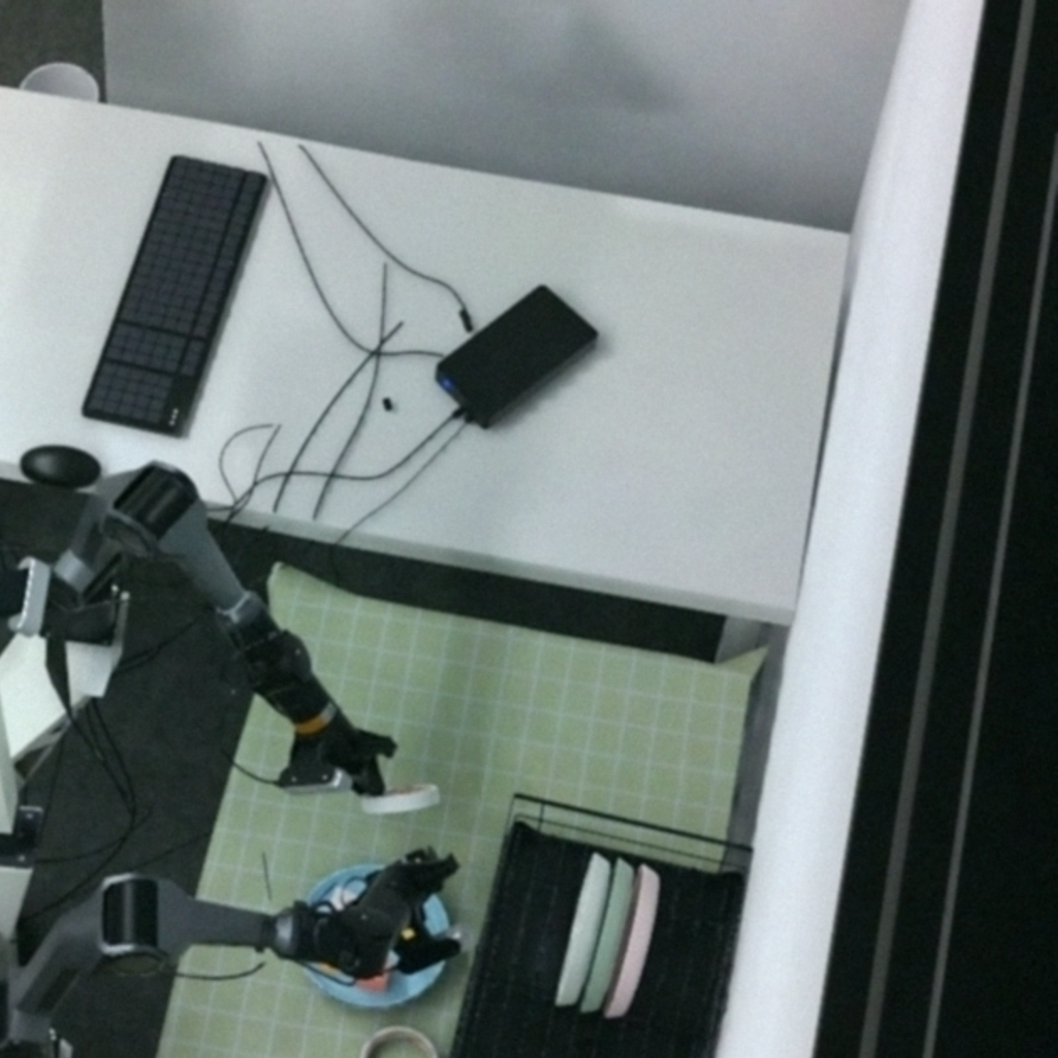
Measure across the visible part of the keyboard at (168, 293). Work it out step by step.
True size ≈ 13.9 cm
Edges: (126, 279), (224, 312)
Size in pixels = √((224 - 126)² + (312 - 279)²) = 103 px
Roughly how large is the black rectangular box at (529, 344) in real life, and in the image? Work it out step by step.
True size ≈ 20.7 cm
Edges: (455, 402), (574, 311)
Size in pixels = √((574 - 455)² + (402 - 311)²) = 150 px
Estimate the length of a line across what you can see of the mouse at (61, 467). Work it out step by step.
True size ≈ 10.6 cm
Edges: (20, 467), (102, 467)
Size in pixels = 102 - 20 = 82 px
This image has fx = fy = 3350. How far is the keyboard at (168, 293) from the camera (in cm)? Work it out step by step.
Distance = focal length × true size / size in pixels = 3350 × 13.9 / 103 = 452.1 cm
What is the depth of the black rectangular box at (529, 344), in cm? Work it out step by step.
Distance = focal length × true size / size in pixels = 3350 × 20.7 / 150 = 462.3 cm
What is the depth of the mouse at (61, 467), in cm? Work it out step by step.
Distance = focal length × true size / size in pixels = 3350 × 10.6 / 82 = 433.0 cm
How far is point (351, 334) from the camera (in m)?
4.41
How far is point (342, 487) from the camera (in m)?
4.29
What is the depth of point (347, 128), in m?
4.96
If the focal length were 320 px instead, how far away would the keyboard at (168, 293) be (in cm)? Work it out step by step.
Distance = focal length × true size / size in pixels = 320 × 13.9 / 103 = 43.2 cm
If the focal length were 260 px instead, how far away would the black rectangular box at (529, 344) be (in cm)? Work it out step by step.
Distance = focal length × true size / size in pixels = 260 × 20.7 / 150 = 35.9 cm
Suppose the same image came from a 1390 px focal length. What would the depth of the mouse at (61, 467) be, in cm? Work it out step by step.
Distance = focal length × true size / size in pixels = 1390 × 10.6 / 82 = 179.7 cm
